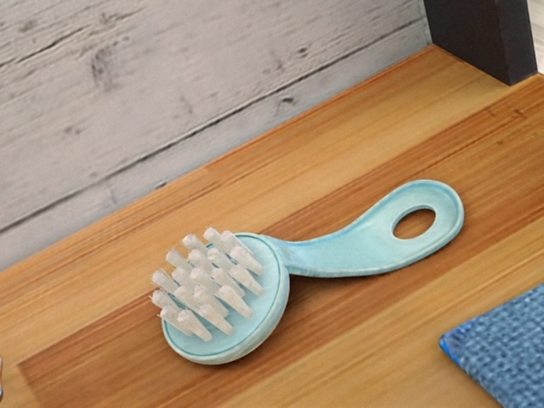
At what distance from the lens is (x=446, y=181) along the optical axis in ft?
1.239

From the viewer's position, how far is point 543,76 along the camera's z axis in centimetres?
41.1

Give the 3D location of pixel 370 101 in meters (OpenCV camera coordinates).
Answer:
(0.035, -0.037, 0.427)

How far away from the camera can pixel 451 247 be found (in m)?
0.352

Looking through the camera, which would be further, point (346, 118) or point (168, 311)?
point (346, 118)

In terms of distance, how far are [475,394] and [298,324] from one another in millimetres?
61

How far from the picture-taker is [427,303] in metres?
0.335

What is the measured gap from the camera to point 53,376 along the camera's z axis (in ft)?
1.156

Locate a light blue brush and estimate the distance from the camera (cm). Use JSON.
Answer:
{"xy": [203, 309], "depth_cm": 32.0}

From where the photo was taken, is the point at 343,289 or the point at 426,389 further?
the point at 343,289

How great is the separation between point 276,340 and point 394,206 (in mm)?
60

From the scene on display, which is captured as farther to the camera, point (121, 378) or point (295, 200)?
point (295, 200)

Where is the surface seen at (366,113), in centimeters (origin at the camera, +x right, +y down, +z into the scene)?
(3.4, -3.2, 42.2)

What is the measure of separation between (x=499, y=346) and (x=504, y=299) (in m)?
0.026

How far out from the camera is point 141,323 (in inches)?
14.24

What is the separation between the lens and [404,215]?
365mm

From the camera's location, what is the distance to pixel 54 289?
1.270 ft

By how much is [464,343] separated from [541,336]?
0.065 feet
